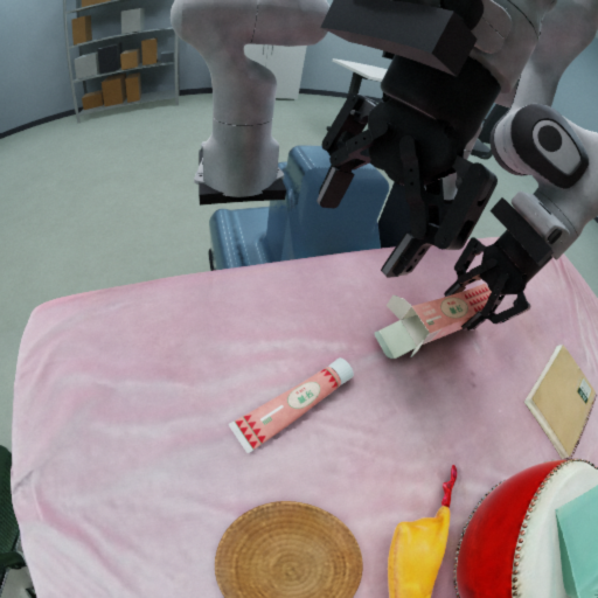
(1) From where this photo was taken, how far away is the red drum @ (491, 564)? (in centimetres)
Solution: approximately 17.2 cm
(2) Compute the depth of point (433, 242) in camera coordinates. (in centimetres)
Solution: approximately 18.2 cm
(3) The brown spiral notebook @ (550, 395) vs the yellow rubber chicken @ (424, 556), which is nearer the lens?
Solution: the yellow rubber chicken
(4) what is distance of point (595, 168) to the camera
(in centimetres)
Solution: approximately 22.0 cm
